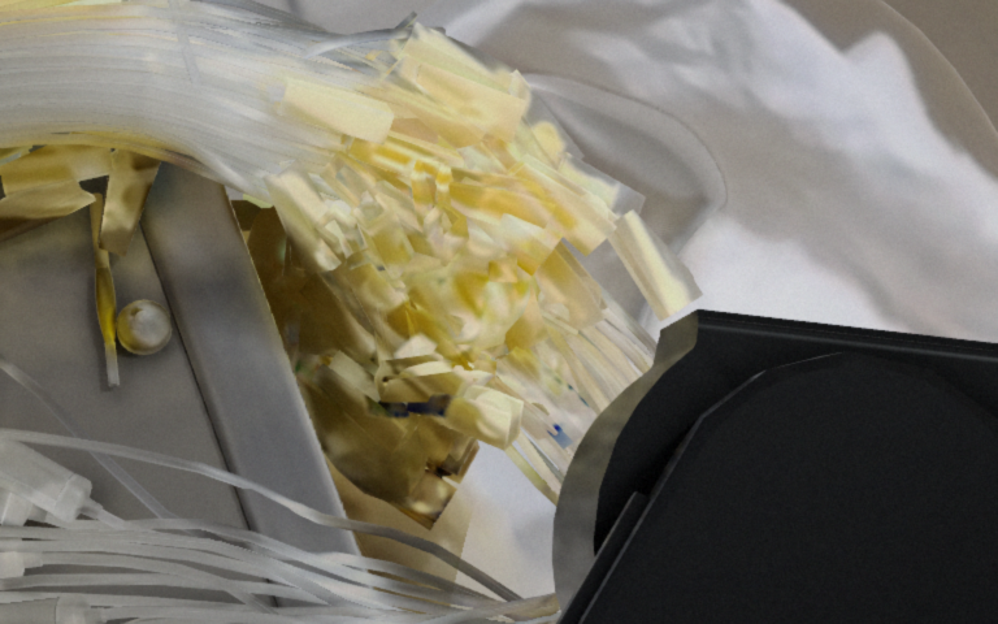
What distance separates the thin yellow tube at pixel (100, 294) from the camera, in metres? 1.25
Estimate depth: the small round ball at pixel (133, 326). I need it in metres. 1.24
